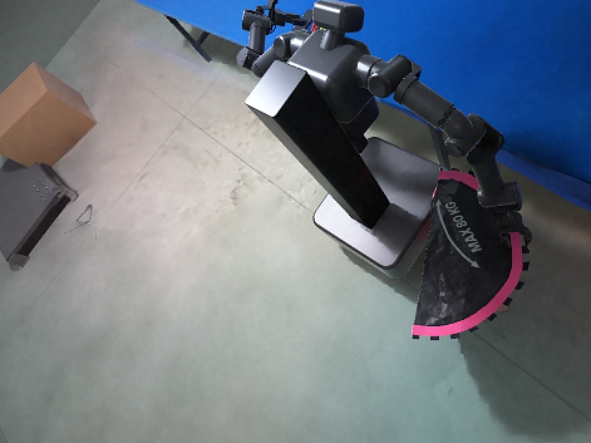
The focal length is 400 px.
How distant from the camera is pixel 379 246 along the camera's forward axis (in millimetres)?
1989

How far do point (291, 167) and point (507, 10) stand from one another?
1.601m

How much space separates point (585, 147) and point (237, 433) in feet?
7.372

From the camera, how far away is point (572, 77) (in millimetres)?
1446

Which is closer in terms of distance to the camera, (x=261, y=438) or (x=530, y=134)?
(x=530, y=134)

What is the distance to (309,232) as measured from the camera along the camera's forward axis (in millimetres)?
2586

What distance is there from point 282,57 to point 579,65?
1.141 meters

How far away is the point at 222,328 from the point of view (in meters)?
2.628

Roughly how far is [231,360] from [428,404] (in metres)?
1.211

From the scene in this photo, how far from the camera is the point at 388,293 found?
220.5cm

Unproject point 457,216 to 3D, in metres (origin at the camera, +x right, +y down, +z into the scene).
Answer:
(0.694, -0.021, 1.646)

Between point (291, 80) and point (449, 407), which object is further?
point (449, 407)

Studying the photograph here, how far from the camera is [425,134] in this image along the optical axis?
2450 millimetres

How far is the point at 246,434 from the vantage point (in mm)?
2296

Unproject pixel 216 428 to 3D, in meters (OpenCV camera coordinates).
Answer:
(-0.459, 1.225, 2.396)

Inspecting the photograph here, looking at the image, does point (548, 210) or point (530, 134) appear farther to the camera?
point (548, 210)

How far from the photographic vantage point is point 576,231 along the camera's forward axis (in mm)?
1871
